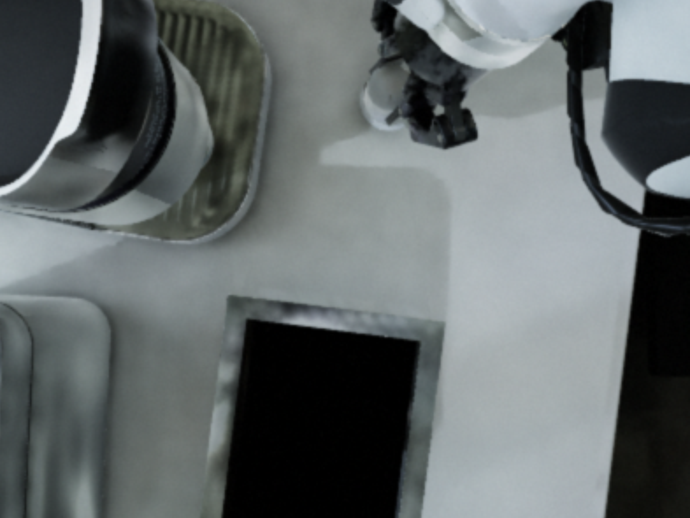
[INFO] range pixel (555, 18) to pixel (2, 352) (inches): 14.9
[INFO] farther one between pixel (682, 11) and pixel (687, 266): pixel (687, 266)
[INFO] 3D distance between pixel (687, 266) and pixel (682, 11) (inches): 44.9
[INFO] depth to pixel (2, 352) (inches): 21.2
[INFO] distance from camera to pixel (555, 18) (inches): 18.7
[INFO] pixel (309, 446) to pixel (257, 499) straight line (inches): 3.5
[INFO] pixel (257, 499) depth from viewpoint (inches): 41.1
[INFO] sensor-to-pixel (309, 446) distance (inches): 41.1
